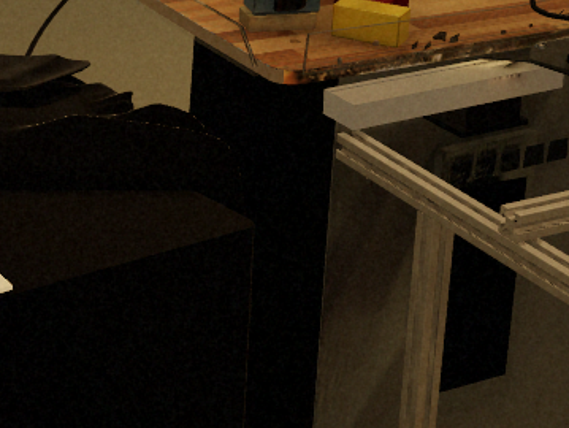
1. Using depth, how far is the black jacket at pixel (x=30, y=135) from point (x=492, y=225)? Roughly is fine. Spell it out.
thirty-six centimetres
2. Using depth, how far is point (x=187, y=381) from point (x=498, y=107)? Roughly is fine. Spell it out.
thirty-three centimetres
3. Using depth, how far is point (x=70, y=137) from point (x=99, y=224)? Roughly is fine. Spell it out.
ten centimetres
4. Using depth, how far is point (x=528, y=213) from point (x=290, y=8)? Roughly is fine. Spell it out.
forty-two centimetres
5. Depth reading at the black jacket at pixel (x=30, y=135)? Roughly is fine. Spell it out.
one hundred thirty-eight centimetres
